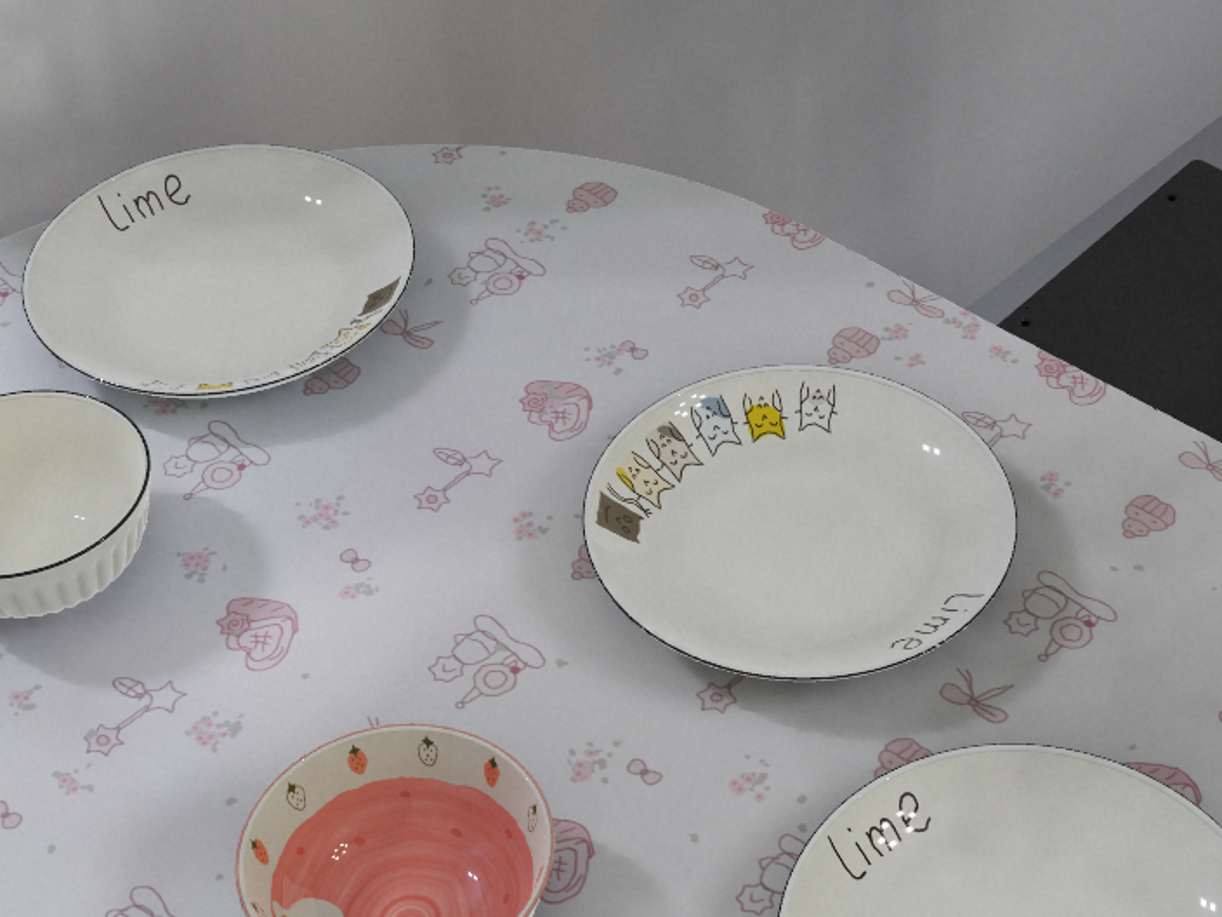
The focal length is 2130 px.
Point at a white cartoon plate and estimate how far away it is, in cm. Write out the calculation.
Location: (271, 282)
Endpoints: (24, 270), (413, 270)
Apparent size = 413 - 24 = 389 px
True size ≈ 20.3 cm
Distance from the camera = focal length · true size / apparent size = 2130 · 20.3 / 389 = 111.2 cm
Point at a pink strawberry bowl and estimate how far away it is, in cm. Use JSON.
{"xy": [417, 848], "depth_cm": 89.2}
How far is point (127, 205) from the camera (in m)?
1.16
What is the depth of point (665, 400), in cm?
104.5
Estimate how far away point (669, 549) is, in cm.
101.1
